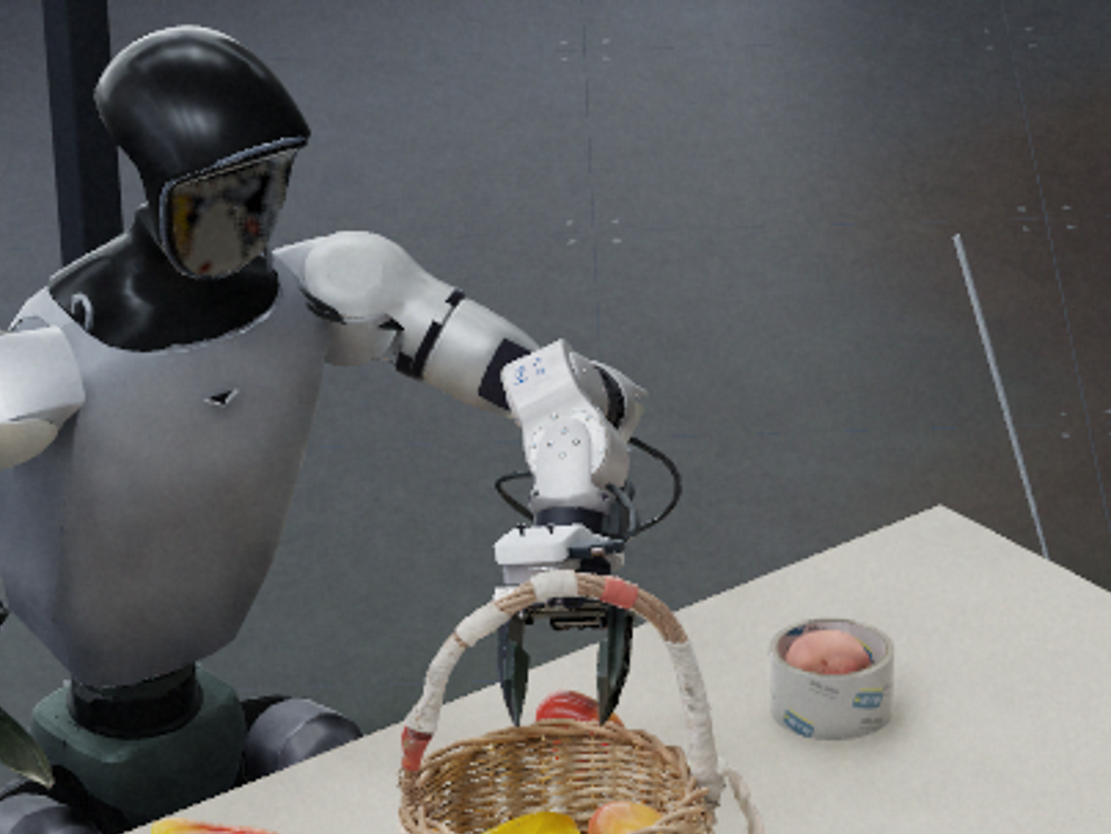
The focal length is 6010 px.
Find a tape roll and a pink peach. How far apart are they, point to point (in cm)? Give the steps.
Tape roll: pixel (845, 719), depth ≈ 408.9 cm
Pink peach: pixel (826, 645), depth ≈ 409.5 cm
Difference across the image ≈ 5.2 cm
Depth difference = 409.5 − 408.9 = 0.6 cm
Straight-line distance = √(difference across the image² + depth difference²) = √(5.2² + 0.6²) = 5.2 cm
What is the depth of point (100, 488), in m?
3.984
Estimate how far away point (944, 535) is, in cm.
435.4
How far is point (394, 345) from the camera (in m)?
4.130
